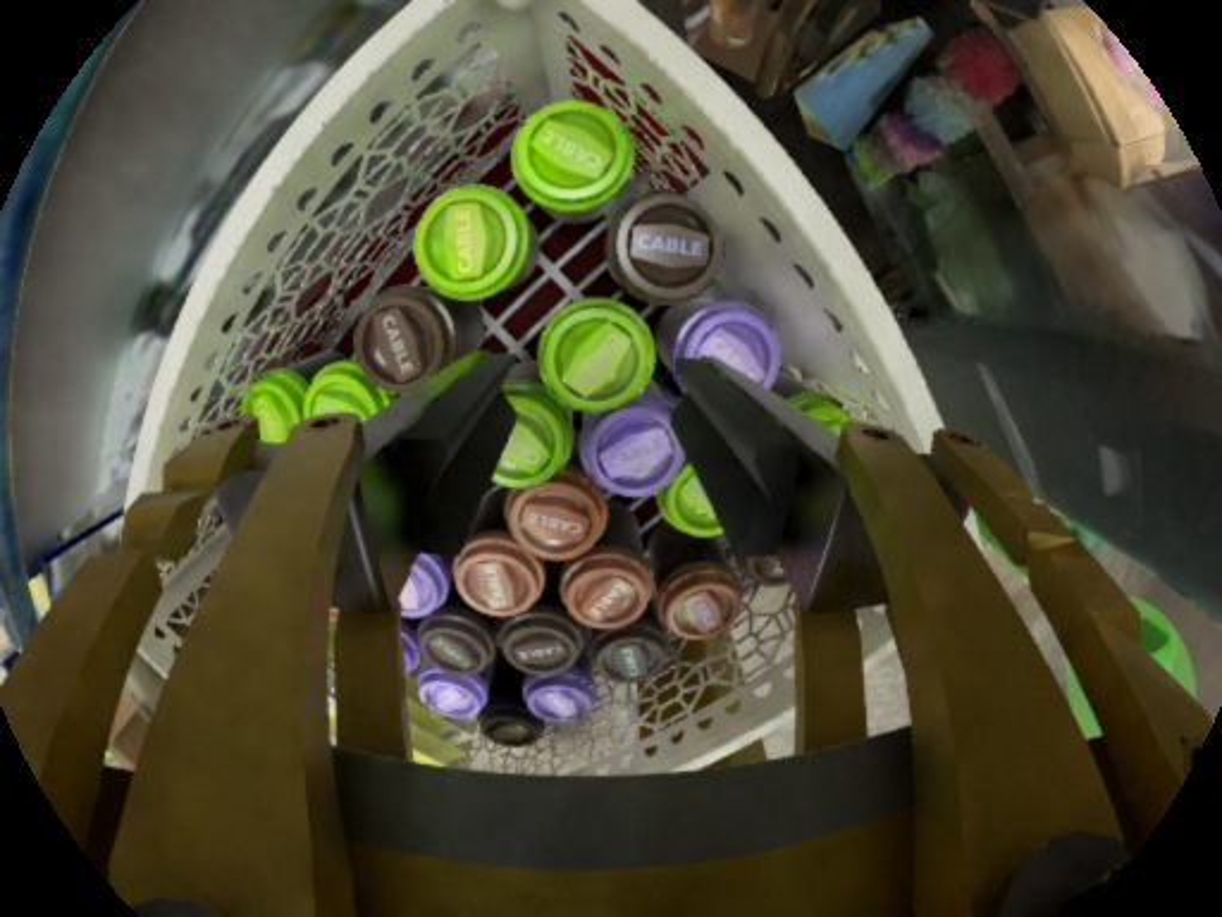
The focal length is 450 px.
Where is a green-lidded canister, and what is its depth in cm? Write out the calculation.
Position in the image: (621, 359)
Edge pixels: (544, 380), (649, 327)
Apparent span = √((649 - 544)² + (380 - 327)²) = 118 px
True span ≈ 5.0 cm
Distance = focal length · true span / apparent span = 450 · 5.0 / 118 = 19.1 cm
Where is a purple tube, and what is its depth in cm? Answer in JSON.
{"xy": [640, 445], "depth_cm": 20.2}
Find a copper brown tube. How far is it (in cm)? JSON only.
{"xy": [552, 533], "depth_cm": 21.8}
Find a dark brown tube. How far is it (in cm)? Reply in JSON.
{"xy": [650, 251], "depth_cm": 16.9}
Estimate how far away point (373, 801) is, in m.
0.01
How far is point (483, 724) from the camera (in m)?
0.28
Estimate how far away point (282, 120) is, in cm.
10.4
